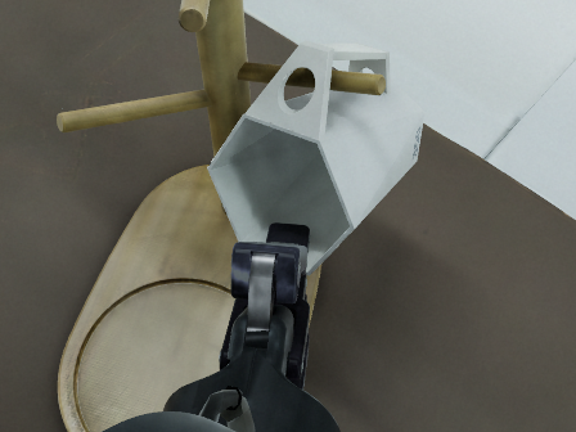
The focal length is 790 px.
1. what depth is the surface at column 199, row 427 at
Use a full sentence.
From where the picture was taken, the surface at column 199, row 427 is about 5.3 inches away.
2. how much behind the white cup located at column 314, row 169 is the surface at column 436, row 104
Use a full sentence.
The additional distance from the camera to the surface at column 436, row 104, beyond the white cup located at column 314, row 169, is 5.2 inches.
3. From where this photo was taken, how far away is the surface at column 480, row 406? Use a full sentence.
The depth of the surface at column 480, row 406 is 18.7 inches.
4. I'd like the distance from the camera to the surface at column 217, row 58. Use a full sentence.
The surface at column 217, row 58 appears at a camera distance of 15.3 inches.
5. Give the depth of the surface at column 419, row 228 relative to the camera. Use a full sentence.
The z-distance from the camera to the surface at column 419, row 228 is 21.0 inches.
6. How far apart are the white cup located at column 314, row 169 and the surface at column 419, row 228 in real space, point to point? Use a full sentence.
Measured point to point, the white cup located at column 314, row 169 and the surface at column 419, row 228 are 4.4 inches apart.
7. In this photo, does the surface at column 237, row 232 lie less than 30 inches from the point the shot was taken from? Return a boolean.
true
